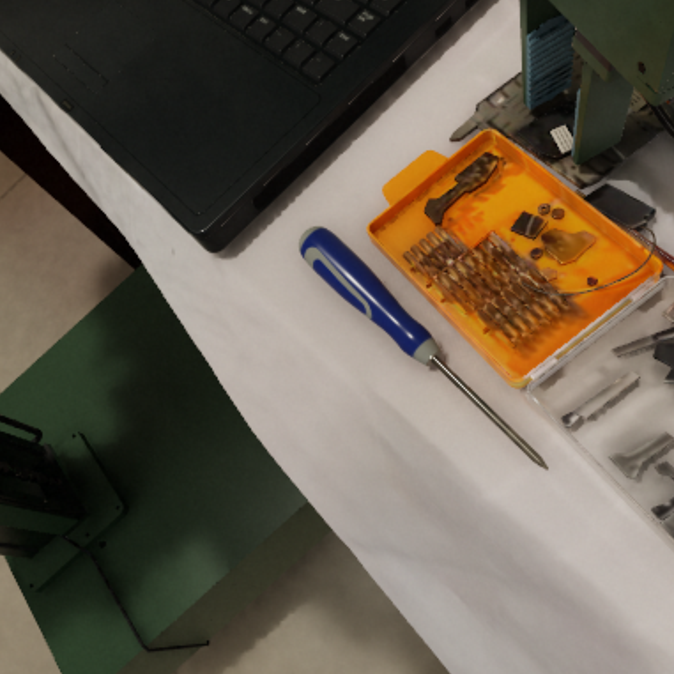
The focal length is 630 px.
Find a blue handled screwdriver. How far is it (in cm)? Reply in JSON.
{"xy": [416, 345], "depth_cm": 31.6}
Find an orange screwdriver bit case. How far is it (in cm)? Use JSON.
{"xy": [515, 326], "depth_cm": 31.6}
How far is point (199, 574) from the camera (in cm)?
86.6
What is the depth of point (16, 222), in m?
1.56
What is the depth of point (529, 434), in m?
0.30
